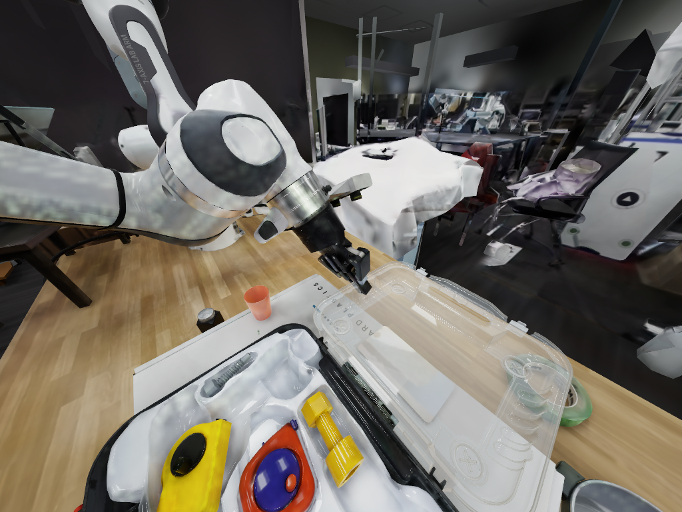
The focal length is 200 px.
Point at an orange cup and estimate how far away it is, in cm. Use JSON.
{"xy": [261, 295], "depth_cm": 36.5}
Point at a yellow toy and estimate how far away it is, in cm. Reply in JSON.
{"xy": [319, 415], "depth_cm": 19.9}
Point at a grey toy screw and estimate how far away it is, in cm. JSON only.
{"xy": [213, 388], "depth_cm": 22.4}
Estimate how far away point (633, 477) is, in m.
0.28
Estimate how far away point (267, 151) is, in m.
0.21
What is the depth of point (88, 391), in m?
0.37
